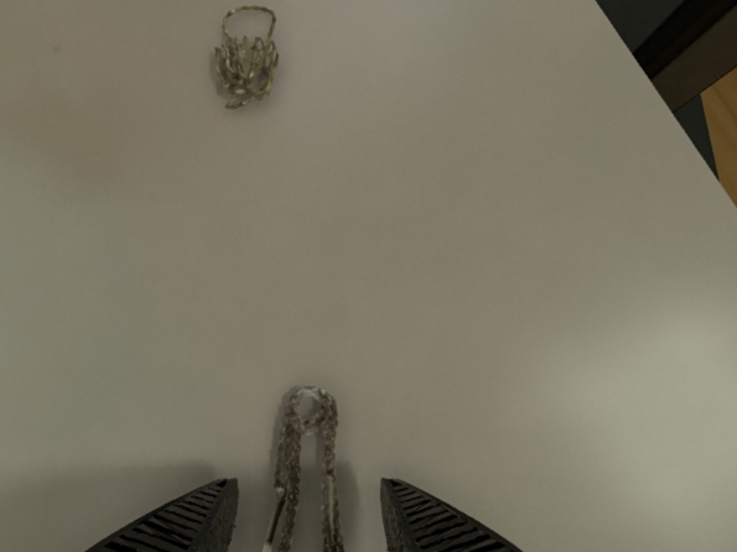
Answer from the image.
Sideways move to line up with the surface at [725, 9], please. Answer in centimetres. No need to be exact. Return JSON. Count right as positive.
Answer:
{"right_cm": 30}
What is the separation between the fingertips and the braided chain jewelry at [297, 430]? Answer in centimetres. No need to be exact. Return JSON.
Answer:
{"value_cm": 2}
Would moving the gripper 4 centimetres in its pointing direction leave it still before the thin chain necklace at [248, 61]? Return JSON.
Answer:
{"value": true}
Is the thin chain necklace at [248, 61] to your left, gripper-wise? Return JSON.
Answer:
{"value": true}
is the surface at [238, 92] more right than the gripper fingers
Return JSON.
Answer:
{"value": false}
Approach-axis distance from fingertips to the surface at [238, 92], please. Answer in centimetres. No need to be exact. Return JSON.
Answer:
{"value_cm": 6}
